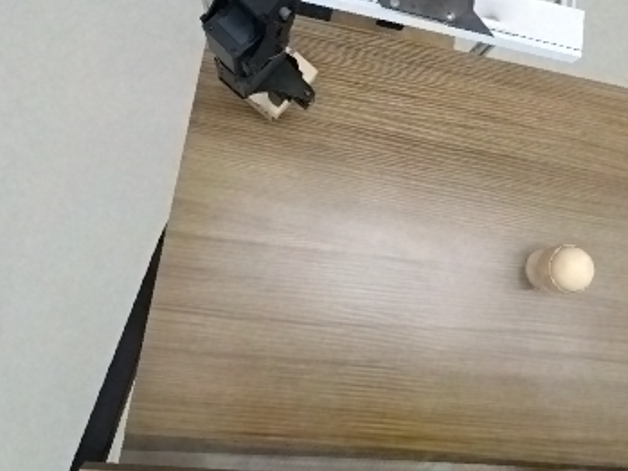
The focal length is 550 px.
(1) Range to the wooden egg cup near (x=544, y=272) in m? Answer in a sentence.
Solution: The z-distance from the camera to the wooden egg cup near (x=544, y=272) is 0.516 meters.
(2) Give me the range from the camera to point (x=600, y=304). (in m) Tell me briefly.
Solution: The photo places point (x=600, y=304) at a depth of 0.570 meters.
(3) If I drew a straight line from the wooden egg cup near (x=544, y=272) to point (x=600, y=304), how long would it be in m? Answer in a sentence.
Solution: As the crow flies, the wooden egg cup near (x=544, y=272) to point (x=600, y=304) is 0.108 meters.
